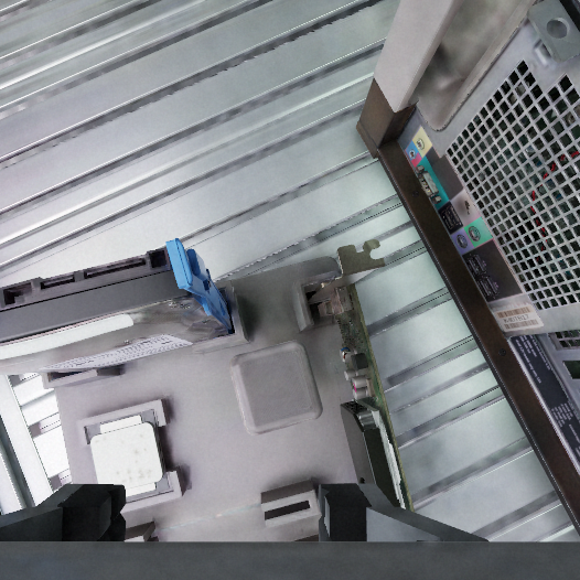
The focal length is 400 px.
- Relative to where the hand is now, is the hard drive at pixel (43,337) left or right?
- left
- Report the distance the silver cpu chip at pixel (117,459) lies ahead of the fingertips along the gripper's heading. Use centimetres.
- Still 15.7 cm.
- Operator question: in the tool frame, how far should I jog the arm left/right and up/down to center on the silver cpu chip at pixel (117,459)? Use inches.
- Go 3.3 in left and 1.4 in down.
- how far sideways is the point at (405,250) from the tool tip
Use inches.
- My estimate is 4.9 in right.
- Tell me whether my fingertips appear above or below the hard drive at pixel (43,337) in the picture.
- In the picture, the fingertips are below the hard drive at pixel (43,337).
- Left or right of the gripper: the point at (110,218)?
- That's left.
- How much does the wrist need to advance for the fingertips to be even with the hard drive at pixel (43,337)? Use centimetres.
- 2.7 cm in the pointing direction.
